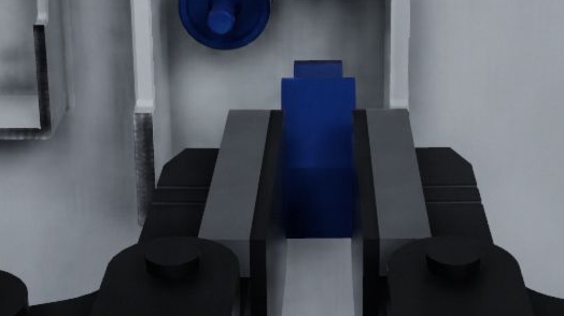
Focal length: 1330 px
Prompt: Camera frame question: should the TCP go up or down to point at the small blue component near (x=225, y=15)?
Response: up

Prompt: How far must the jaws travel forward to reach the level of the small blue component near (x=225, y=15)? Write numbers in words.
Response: three centimetres

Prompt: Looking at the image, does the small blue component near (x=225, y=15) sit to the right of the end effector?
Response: no

